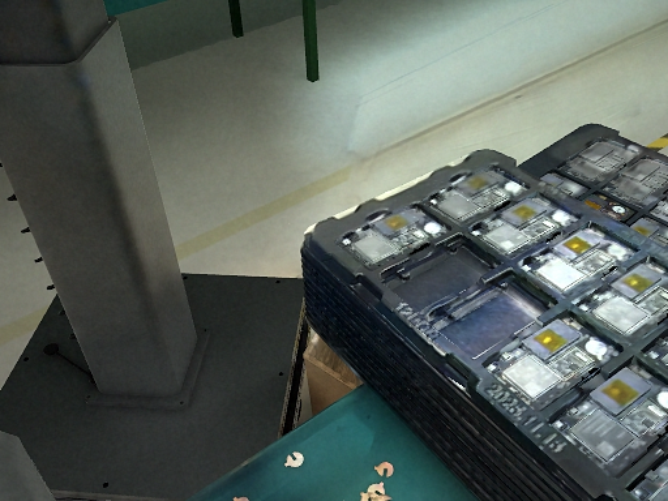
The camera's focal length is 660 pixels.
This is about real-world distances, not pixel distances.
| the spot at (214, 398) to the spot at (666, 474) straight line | 79 cm. |
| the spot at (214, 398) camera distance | 118 cm. |
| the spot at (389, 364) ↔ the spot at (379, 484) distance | 13 cm. |
